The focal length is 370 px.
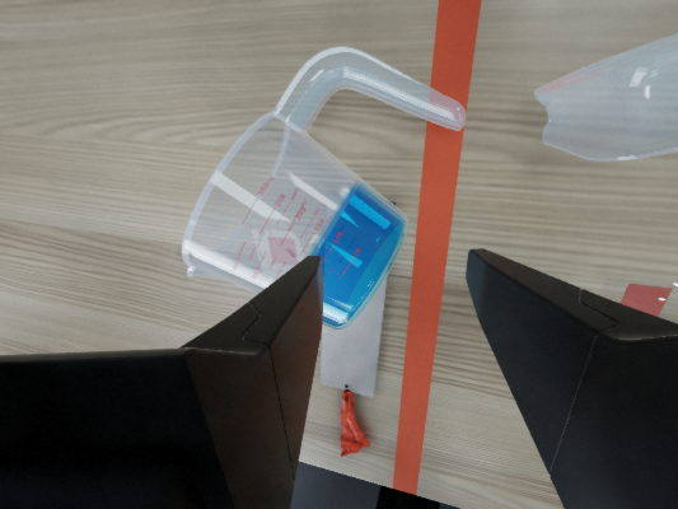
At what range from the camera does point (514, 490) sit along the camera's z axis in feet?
0.895

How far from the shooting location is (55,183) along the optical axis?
0.995 ft

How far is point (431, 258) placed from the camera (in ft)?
0.744

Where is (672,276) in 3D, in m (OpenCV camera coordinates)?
(0.175, 0.012, 0.190)

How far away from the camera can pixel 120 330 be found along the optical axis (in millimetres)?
346

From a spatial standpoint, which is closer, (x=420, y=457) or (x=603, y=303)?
(x=603, y=303)

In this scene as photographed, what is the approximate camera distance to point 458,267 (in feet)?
0.734

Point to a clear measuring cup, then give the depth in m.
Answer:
[284,211], 0.156 m

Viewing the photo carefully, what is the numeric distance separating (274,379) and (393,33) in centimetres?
18.9

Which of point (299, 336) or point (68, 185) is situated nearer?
point (299, 336)

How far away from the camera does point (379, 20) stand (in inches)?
7.45

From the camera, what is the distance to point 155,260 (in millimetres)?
300

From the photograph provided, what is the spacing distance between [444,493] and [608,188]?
0.257 meters

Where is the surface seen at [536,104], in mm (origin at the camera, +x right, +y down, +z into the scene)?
(98, -74, 181)

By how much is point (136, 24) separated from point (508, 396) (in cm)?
33.9

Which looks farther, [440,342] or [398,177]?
[440,342]

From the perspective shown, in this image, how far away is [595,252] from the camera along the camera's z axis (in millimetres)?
197

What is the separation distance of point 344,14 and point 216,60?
0.272 feet
